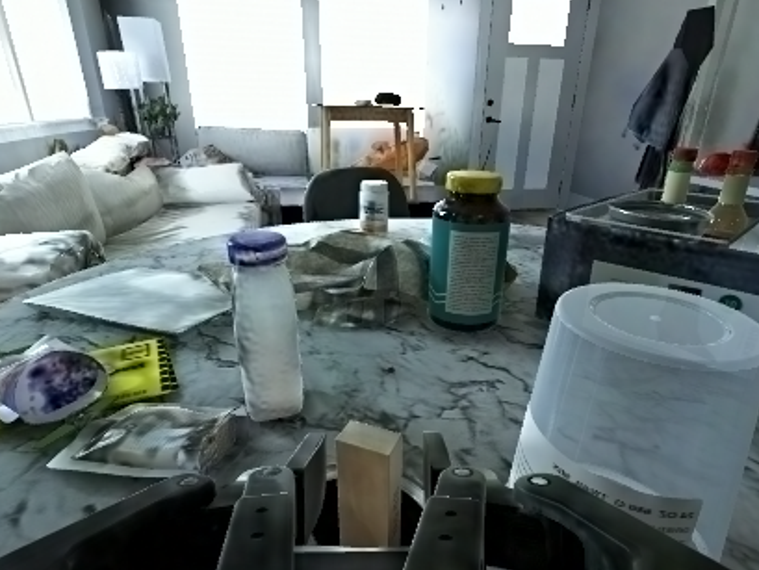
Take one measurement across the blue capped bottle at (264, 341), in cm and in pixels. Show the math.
Actual span ≈ 4.2 cm
Opposite edges: (236, 344), (298, 339)
Span in pixels = √((298 - 236)² + (344 - 339)²) = 62 px
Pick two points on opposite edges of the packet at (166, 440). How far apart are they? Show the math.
Actual span ≈ 11.4 cm
Opposite edges: (76, 436), (246, 444)
Span in pixels = √((246 - 76)² + (444 - 436)²) = 170 px
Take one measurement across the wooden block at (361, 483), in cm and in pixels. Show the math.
Actual span ≈ 2.7 cm
Opposite edges: (337, 483), (400, 483)
Span in pixels = 400 - 337 = 63 px
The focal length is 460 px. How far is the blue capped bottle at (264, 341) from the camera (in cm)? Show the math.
Depth = focal length × actual span / span in pixels = 460 × 4.2 / 62 = 31.2 cm
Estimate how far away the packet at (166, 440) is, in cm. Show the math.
Depth = focal length × actual span / span in pixels = 460 × 11.4 / 170 = 30.8 cm
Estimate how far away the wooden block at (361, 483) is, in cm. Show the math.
Depth = focal length × actual span / span in pixels = 460 × 2.7 / 63 = 19.7 cm
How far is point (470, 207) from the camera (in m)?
0.45
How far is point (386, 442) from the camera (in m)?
0.19
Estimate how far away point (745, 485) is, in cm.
30.1
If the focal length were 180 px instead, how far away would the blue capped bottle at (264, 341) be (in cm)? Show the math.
Depth = focal length × actual span / span in pixels = 180 × 4.2 / 62 = 12.2 cm
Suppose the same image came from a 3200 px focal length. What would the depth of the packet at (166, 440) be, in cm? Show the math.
Depth = focal length × actual span / span in pixels = 3200 × 11.4 / 170 = 214.6 cm
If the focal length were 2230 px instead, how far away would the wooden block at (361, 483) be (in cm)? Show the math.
Depth = focal length × actual span / span in pixels = 2230 × 2.7 / 63 = 95.6 cm
